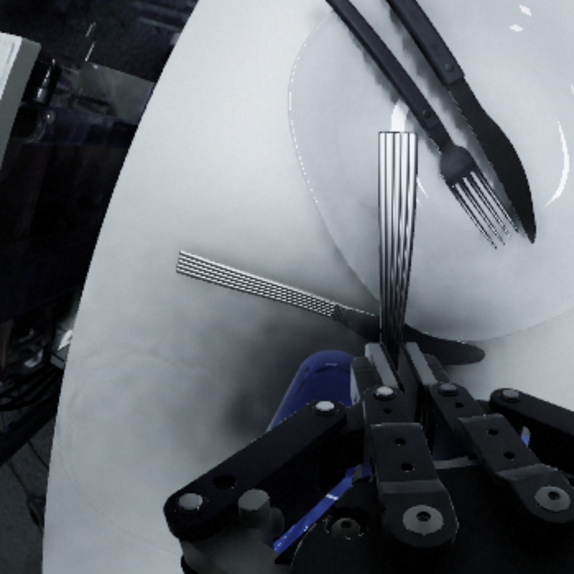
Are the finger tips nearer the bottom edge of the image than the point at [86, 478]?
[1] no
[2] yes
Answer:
[1]
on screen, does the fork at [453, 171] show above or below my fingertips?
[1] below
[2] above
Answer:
[2]
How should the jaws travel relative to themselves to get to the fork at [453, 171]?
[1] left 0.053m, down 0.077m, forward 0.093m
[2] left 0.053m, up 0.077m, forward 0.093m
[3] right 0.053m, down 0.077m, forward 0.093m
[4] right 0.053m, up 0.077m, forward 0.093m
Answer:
[4]
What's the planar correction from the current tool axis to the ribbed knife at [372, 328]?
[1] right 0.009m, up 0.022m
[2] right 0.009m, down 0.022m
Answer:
[2]
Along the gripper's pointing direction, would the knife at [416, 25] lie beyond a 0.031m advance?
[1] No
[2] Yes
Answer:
[2]
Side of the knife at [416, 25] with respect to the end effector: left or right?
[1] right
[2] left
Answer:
[1]
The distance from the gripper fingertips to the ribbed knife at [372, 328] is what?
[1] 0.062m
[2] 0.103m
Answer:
[2]
